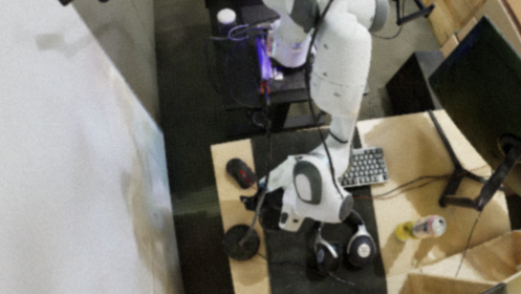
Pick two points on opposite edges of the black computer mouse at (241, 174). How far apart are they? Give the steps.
True span ≈ 11.5 cm
Edges: (229, 160), (252, 185)
Span in pixels = √((252 - 229)² + (185 - 160)²) = 34 px
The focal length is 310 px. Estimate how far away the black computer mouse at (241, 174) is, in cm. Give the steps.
Distance = focal length × true span / span in pixels = 310 × 11.5 / 34 = 104.9 cm
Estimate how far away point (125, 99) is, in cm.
123.2
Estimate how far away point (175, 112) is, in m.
1.950
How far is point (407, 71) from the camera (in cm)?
159.4
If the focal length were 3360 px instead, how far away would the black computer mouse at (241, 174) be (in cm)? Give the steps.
Distance = focal length × true span / span in pixels = 3360 × 11.5 / 34 = 1136.5 cm
